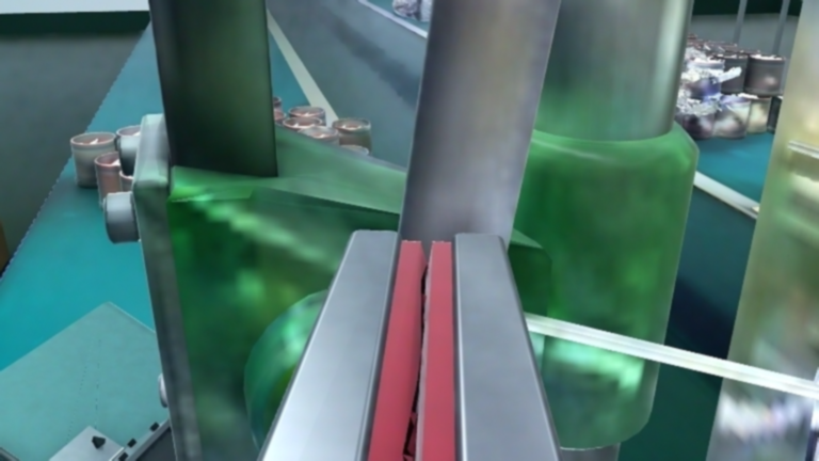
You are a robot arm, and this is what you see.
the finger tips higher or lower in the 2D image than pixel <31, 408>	Higher
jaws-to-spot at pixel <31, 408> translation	Left 15.3 centimetres; down 12.5 centimetres; forward 14.5 centimetres
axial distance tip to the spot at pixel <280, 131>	12.1 centimetres
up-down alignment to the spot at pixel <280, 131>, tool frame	Down 1.0 centimetres
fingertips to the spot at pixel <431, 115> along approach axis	2.0 centimetres
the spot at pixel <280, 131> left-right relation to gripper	Left
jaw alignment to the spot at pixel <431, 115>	Right 0.0 centimetres; up 1.7 centimetres
